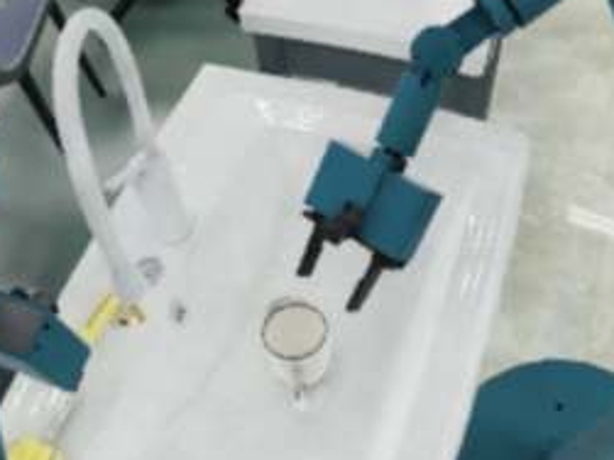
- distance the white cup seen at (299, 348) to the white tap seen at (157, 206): 27 centimeters
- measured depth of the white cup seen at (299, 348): 77 centimeters
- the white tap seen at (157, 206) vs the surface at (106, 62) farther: the surface at (106, 62)
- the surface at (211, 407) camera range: 72 centimeters
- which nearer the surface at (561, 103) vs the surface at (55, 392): the surface at (55, 392)
